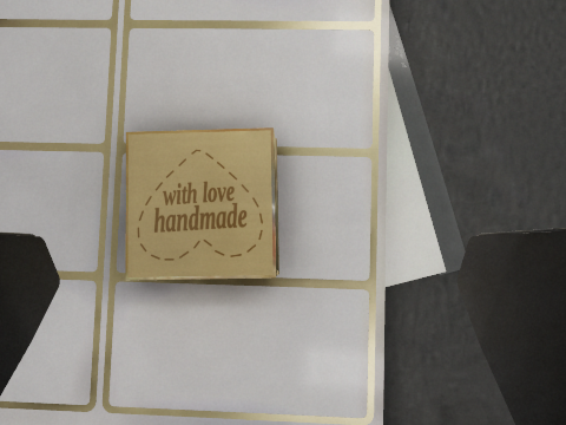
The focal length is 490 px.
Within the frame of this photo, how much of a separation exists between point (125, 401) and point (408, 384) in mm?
109

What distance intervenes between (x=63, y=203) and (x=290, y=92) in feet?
0.328

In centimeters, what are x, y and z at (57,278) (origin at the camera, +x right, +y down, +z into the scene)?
(-4.2, 1.2, 9.1)

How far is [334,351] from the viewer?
18.4 centimetres

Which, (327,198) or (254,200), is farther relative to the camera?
(327,198)

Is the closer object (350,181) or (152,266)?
(152,266)

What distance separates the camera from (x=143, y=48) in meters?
0.196

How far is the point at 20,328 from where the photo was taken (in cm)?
7.8

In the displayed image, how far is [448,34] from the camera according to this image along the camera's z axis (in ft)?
0.642

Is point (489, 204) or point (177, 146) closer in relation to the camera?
point (177, 146)

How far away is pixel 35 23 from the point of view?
0.199 m

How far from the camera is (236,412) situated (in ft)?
0.606

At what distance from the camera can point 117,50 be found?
197 mm

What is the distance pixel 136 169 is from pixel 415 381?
5.18 inches

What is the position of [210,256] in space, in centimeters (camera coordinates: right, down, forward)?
(-2.4, 1.5, 16.4)

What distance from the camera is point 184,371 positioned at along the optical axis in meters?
0.187
